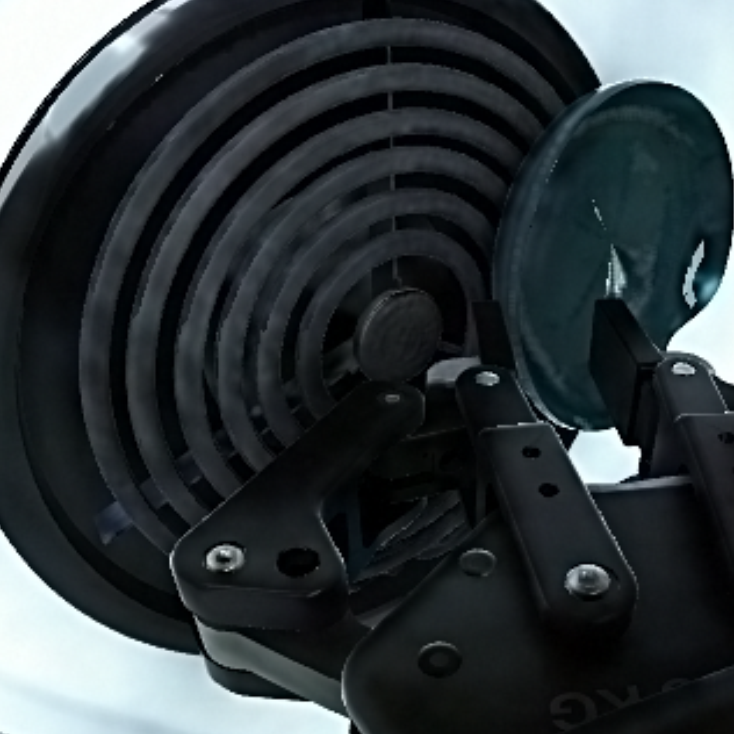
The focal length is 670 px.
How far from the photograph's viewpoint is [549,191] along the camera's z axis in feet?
0.671

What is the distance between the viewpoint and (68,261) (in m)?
0.155

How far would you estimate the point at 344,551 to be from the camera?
113 mm

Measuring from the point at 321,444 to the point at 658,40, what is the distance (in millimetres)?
216

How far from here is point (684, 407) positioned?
11.2 centimetres

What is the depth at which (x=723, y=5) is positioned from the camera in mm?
239

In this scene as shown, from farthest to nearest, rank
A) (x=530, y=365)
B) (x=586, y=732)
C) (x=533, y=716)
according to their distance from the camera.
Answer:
(x=530, y=365) > (x=533, y=716) > (x=586, y=732)

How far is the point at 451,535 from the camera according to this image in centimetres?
25.4

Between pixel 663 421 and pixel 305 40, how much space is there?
0.117 m

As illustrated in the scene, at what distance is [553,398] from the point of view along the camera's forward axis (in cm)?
22.8

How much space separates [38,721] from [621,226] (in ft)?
0.882

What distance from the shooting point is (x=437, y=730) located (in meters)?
0.066

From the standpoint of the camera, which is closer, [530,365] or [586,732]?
[586,732]

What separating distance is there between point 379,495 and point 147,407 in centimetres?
6.7

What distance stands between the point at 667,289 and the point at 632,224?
0.043 meters

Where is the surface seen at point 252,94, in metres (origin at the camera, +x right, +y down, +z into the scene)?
(-0.027, -0.062, 0.145)

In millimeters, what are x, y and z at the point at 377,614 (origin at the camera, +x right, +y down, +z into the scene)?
(3, 98, 255)

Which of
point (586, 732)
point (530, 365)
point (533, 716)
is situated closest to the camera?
point (586, 732)

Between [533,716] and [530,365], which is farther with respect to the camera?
[530,365]

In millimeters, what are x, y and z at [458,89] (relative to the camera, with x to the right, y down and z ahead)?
(25, -77, 176)

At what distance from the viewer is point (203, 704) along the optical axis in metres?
0.230

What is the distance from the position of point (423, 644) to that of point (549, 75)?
0.188 metres
